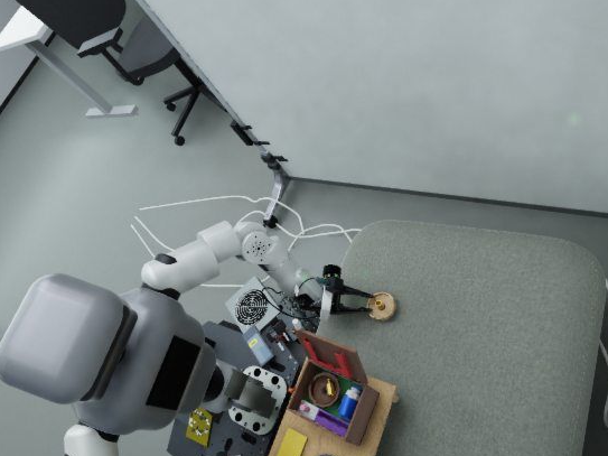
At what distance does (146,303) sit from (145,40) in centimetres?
183.1

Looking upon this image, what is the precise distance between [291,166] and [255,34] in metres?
0.648

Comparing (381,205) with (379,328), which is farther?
(381,205)

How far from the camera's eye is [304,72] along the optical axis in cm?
117.6

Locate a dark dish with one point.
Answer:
(319, 398)

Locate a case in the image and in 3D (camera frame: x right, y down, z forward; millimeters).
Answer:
(324,352), at (35, 230, 793)

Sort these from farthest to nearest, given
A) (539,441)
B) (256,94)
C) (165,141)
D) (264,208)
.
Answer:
(165,141) → (264,208) → (256,94) → (539,441)

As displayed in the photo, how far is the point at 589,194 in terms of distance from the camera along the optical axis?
45.89 inches

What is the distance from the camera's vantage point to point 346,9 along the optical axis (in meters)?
0.942

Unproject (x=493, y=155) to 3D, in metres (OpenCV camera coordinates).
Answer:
(0.486, -0.187, 1.176)

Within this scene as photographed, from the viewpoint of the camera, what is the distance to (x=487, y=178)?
4.186 feet

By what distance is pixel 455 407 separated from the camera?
2.811 ft

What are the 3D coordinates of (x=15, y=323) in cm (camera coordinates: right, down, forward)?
(-41.3, 13.6, 57.7)

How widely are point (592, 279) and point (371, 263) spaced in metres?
0.453

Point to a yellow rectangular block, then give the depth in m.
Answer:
[295, 447], 0.855 m

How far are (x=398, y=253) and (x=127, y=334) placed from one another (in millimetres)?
679

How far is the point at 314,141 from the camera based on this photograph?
1.475m

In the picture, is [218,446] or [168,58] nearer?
[218,446]

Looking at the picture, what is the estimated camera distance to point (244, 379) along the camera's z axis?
42.72 inches

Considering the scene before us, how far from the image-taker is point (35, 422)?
186.4cm
